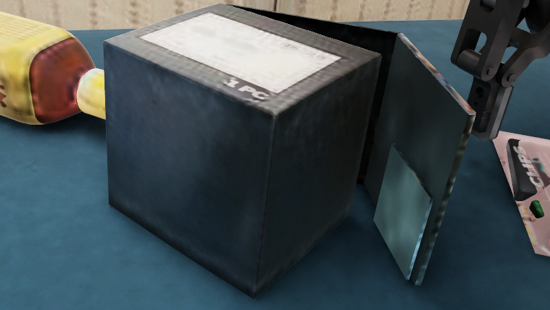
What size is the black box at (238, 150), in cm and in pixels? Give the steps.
Physical size: about 16.5 cm
Opposite edges: (105, 128), (452, 187)
Size in pixels = sqrt((452 - 105)^2 + (187 - 128)^2) = 352 px
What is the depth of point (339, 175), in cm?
29.1
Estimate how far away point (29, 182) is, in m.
0.339
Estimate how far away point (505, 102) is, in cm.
34.3
